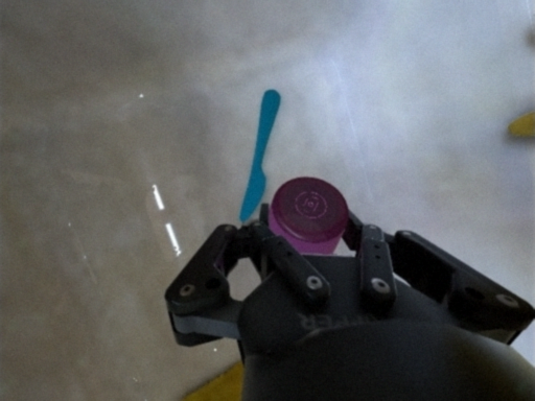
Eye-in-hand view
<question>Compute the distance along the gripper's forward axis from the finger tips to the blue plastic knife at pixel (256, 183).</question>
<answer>73mm.</answer>
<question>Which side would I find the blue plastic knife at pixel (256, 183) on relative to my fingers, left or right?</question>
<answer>Left.</answer>
